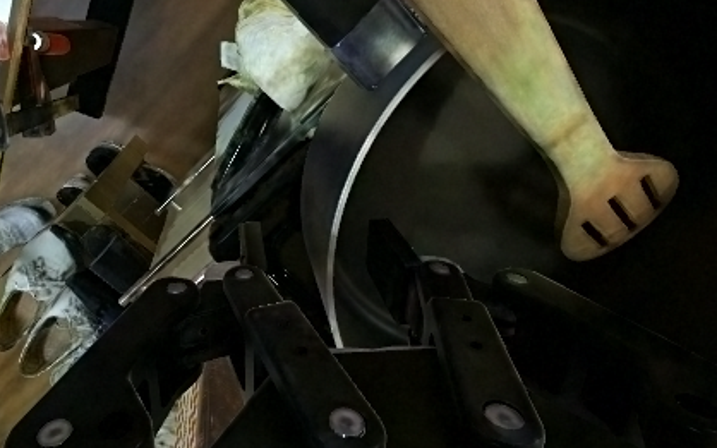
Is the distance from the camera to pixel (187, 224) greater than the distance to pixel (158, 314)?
Yep
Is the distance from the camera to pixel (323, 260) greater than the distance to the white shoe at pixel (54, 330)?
Nope
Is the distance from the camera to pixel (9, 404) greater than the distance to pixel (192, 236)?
Yep
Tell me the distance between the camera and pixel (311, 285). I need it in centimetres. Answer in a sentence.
From the lens, pixel (311, 285) is about 27.6 centimetres away.
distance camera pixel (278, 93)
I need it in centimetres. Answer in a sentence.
As far as I can tell, pixel (278, 93) is 28.1 centimetres from the camera.
